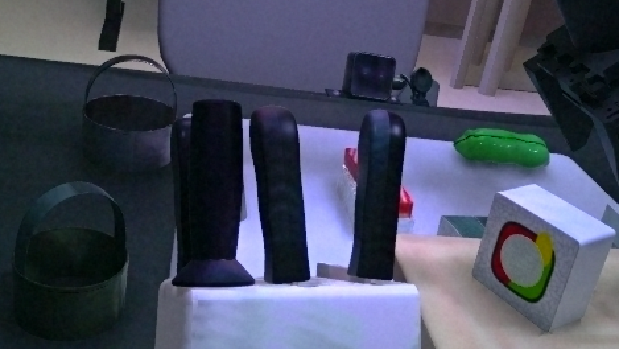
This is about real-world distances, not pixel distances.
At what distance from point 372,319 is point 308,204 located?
307 millimetres

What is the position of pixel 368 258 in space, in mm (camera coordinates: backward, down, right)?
(-222, 26, 18)

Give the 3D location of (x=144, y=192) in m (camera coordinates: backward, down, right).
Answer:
(-0.510, 0.012, -0.114)

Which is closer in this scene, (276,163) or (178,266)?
(276,163)

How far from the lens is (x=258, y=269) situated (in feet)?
1.431

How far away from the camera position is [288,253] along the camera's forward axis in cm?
21.5

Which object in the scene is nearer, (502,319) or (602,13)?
(502,319)

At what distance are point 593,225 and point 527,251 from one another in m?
0.024

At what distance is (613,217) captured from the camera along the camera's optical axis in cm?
54.8

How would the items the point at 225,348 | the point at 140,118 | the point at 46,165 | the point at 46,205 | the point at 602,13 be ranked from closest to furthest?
1. the point at 225,348
2. the point at 46,205
3. the point at 602,13
4. the point at 46,165
5. the point at 140,118

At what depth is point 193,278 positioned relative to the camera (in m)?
0.204

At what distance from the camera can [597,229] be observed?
0.241m

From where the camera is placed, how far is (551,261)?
241 millimetres

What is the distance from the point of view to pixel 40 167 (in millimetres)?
517

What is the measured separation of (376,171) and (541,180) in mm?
441

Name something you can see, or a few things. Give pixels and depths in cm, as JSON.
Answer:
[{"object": "toy kitchen knife", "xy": [284, 142], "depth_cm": 21.7}, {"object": "green handled ring", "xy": [54, 306], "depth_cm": 35.7}, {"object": "small round grey container", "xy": [114, 126], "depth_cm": 58.2}]

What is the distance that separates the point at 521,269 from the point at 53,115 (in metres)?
0.450

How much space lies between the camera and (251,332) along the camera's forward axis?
0.201 metres
